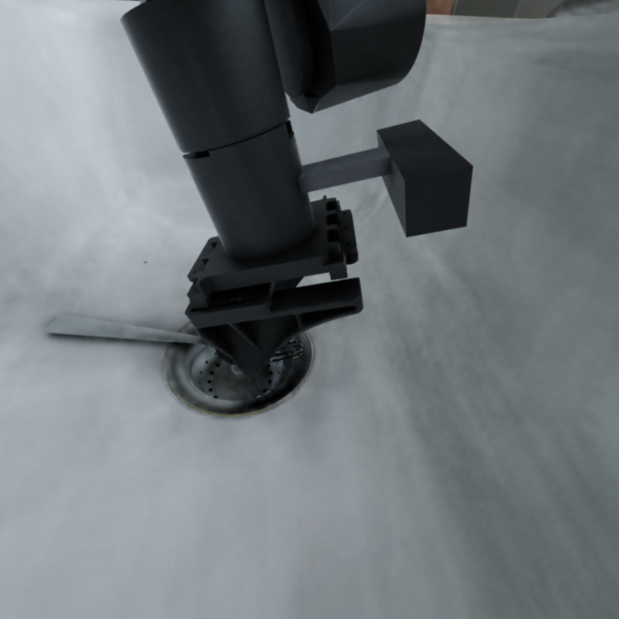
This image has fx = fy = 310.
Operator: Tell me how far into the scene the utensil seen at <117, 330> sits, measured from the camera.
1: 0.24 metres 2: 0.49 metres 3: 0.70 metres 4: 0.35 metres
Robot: 1
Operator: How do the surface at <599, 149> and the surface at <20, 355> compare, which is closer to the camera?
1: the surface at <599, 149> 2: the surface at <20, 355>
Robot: 1
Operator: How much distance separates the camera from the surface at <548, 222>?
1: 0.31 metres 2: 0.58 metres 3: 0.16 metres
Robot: 3
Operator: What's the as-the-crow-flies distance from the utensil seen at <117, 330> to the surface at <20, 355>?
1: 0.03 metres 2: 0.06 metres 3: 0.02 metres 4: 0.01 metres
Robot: 2
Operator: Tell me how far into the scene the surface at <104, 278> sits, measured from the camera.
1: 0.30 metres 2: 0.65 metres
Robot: 1
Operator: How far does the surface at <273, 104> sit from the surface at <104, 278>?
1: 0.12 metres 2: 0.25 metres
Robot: 2
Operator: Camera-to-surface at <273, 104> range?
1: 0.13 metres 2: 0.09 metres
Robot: 1
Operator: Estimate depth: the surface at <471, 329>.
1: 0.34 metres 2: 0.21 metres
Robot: 2
